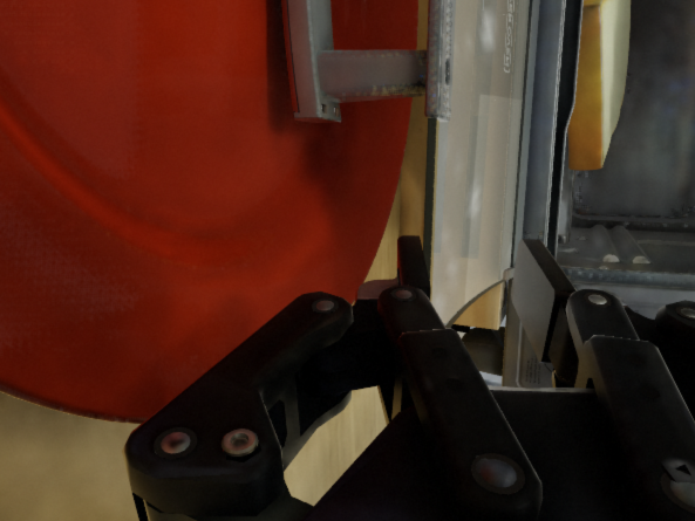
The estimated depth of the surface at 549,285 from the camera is 5 inches.
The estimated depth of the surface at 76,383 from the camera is 4 inches.
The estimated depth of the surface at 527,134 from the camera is 12 inches.
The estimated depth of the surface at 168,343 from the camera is 5 inches.
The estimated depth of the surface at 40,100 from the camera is 4 inches.
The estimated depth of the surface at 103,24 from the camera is 5 inches.
